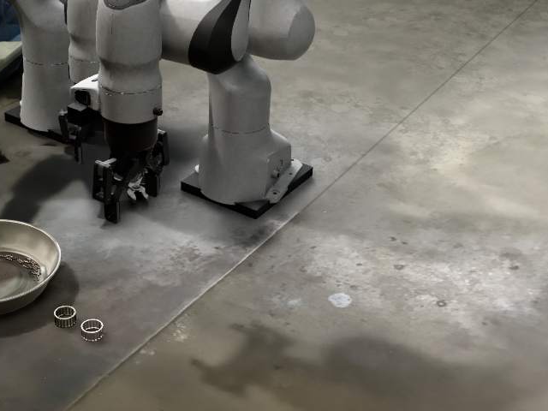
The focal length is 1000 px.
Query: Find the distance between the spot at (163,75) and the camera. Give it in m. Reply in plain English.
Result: Looks like 2.32 m.
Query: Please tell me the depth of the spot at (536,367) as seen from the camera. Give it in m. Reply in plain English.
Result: Estimated at 1.51 m.
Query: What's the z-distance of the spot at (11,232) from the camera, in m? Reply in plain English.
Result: The depth is 1.68 m.
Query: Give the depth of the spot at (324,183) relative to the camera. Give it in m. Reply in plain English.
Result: Approximately 1.94 m.
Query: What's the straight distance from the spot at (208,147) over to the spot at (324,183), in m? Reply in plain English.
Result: roughly 0.26 m
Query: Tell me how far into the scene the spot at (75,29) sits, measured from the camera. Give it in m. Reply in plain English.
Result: That's 1.66 m.
